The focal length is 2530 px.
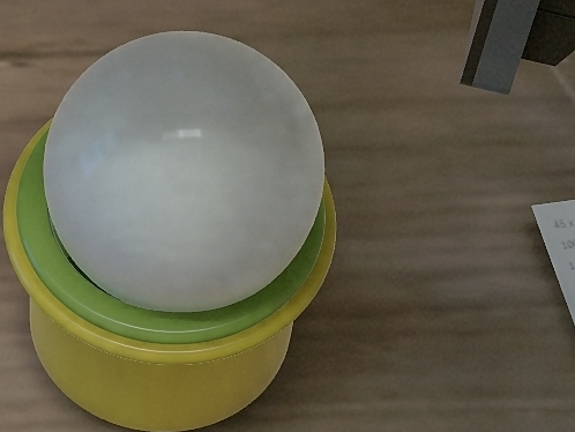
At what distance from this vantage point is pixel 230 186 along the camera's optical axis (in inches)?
14.87

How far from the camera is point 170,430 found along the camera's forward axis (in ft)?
1.41

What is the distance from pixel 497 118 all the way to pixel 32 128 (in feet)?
0.28

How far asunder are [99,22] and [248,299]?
0.10 metres

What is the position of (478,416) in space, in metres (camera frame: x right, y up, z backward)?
(0.033, -0.035, -0.441)

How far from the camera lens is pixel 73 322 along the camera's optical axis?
401 mm

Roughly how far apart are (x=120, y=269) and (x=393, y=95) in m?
0.10

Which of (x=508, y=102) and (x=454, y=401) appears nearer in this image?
(x=454, y=401)

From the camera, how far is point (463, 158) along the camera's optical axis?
47.0cm

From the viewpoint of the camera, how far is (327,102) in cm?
47.4

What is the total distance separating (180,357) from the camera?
1.312 feet

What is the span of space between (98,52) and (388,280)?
2.81 inches

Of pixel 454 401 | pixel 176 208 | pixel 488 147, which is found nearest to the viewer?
pixel 176 208

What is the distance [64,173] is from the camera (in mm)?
386

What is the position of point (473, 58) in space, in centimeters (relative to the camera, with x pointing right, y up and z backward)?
(2.4, 2.0, -32.8)

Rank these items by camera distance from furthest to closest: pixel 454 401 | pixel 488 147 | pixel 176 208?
pixel 488 147 > pixel 454 401 > pixel 176 208

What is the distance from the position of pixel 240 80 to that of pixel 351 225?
3.24 inches

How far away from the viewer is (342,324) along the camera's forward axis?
44.9 centimetres

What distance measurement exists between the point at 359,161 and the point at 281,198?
86mm

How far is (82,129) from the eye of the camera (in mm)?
383

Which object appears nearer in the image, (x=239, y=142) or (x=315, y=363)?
(x=239, y=142)

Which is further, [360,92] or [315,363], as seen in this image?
[360,92]

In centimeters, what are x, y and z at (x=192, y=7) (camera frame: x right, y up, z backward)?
(-1.8, 4.0, -48.3)
